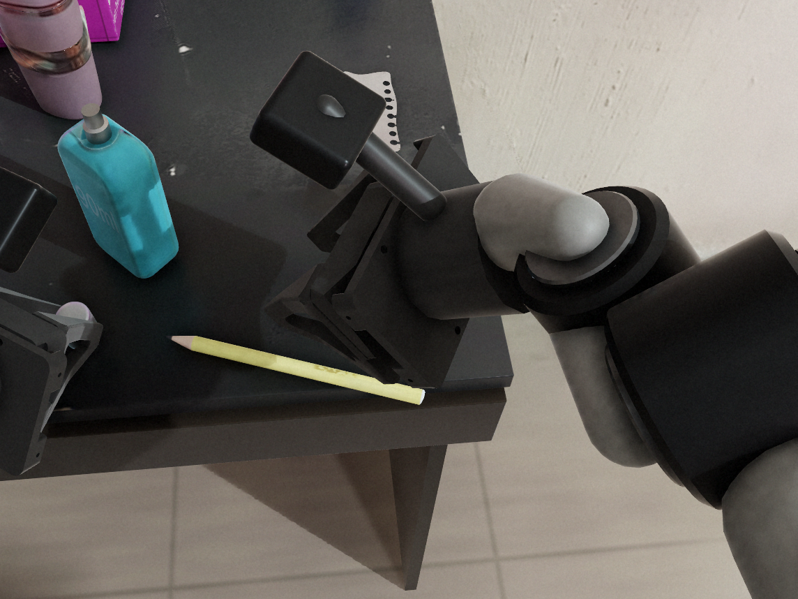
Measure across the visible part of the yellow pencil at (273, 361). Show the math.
Physical size: about 16.0 cm
Opposite edges: (166, 336), (423, 397)
Size in pixels = sqrt((423 - 166)^2 + (397 - 336)^2) = 264 px
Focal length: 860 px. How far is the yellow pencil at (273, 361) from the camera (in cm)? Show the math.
Distance = focal length * physical size / size in pixels = 860 * 16.0 / 264 = 52.1 cm
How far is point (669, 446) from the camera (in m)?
0.23
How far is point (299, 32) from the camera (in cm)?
70.3
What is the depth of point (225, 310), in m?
0.54
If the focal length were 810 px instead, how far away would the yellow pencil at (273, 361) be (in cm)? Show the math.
Distance = focal length * physical size / size in pixels = 810 * 16.0 / 264 = 49.1 cm
